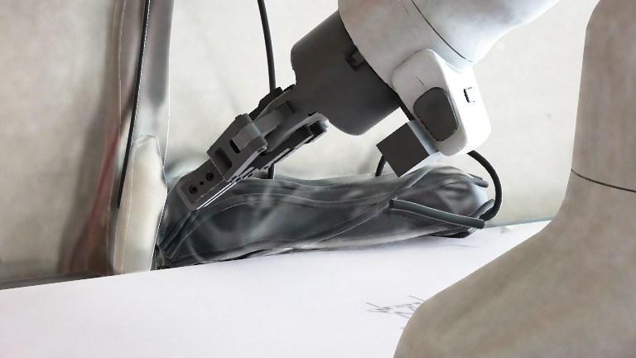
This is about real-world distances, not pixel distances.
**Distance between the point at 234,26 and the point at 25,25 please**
The distance from the point at 234,26 to the point at 25,25 is 18.0 centimetres.

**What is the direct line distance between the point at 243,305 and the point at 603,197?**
The actual distance between the point at 243,305 and the point at 603,197 is close to 36.6 centimetres.

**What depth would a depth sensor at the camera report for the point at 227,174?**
The z-distance from the camera to the point at 227,174 is 93.0 centimetres.

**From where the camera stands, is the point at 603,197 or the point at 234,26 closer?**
Depth-wise, of the point at 603,197 and the point at 234,26, the nearer is the point at 603,197.

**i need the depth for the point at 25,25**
Seen from the camera, the point at 25,25 lies at a depth of 96.3 centimetres.

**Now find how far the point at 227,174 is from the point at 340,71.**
As the crow flies, the point at 340,71 to the point at 227,174 is 10.5 centimetres.

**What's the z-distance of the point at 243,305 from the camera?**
The z-distance from the camera to the point at 243,305 is 93.9 centimetres.

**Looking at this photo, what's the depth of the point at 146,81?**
In this image, the depth of the point at 146,81 is roughly 102.2 centimetres.

